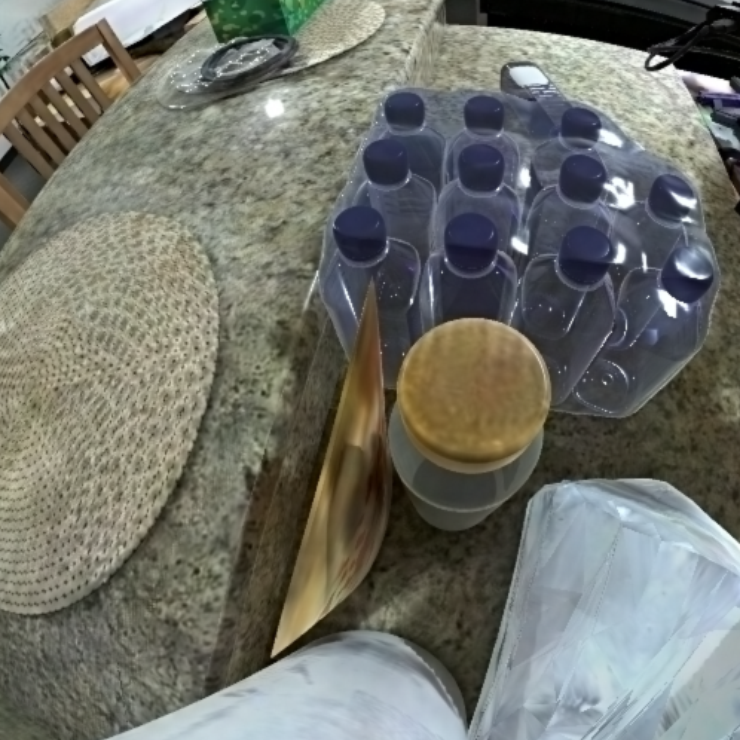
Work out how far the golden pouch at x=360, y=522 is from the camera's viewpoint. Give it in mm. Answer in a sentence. Looking through the camera, the golden pouch at x=360, y=522 is about 210 mm away.
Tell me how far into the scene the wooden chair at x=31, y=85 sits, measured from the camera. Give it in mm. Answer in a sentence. The wooden chair at x=31, y=85 sits 580 mm from the camera.
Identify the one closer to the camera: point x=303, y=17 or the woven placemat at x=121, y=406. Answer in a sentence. Comparing point x=303, y=17 with the woven placemat at x=121, y=406, the nearer to the camera is the woven placemat at x=121, y=406.
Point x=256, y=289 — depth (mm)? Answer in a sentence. The camera's distance to point x=256, y=289 comes out to 311 mm.
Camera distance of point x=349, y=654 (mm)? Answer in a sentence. The estimated depth of point x=349, y=654 from the camera is 222 mm.
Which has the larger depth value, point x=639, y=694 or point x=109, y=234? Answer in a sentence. Between point x=639, y=694 and point x=109, y=234, the one lying at greater depth is point x=109, y=234.
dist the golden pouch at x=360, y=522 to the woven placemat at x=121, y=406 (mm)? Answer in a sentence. The golden pouch at x=360, y=522 and the woven placemat at x=121, y=406 sit about 199 mm from each other.
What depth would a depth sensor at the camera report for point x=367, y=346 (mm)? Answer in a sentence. From where the picture was taken, point x=367, y=346 is about 196 mm away.
